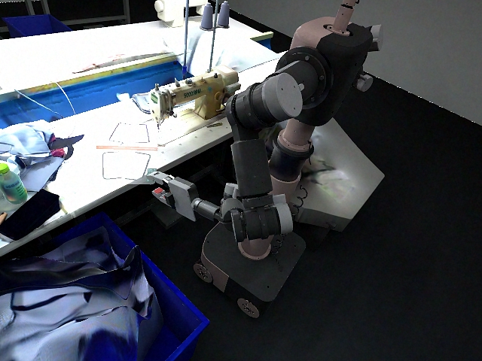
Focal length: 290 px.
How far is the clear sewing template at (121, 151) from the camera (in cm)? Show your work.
Actual size ≈ 25.6 cm
Endpoints: (95, 150), (156, 154)
Size in pixels = sqrt((156 - 95)^2 + (154 - 150)^2) = 61 px
Distance = focal length * actual size / size in pixels = 290 * 25.6 / 61 = 121.7 cm
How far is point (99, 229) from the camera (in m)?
1.236
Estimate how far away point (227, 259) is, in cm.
154.1
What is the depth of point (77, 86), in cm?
167.4
